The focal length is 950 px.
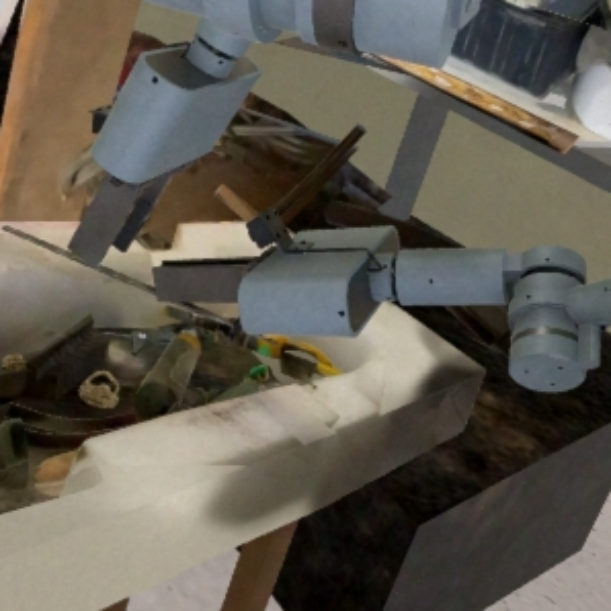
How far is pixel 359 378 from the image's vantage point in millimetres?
984

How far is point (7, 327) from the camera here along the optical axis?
0.98 metres

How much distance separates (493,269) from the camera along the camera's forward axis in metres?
0.68

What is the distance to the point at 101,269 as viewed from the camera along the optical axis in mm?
802

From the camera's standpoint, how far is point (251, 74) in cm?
74.2

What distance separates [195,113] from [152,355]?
1.333 feet

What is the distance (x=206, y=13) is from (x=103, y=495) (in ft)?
1.55

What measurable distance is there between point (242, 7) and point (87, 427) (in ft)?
2.06

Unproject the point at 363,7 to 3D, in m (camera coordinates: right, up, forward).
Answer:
(0.018, 0.094, 0.290)

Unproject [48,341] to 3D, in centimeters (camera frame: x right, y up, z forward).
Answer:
(-27.3, -3.6, 102.5)

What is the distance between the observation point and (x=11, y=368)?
0.93 meters

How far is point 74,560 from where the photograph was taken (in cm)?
69.0

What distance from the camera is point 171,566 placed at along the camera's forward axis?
0.79 m

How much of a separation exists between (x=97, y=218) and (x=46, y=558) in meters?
0.25

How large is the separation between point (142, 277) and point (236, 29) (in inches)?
29.65

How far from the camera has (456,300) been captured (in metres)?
0.70

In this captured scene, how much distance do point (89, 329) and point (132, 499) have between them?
29.2 cm

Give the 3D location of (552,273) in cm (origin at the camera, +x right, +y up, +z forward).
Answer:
(17.2, 2.3, 65.3)
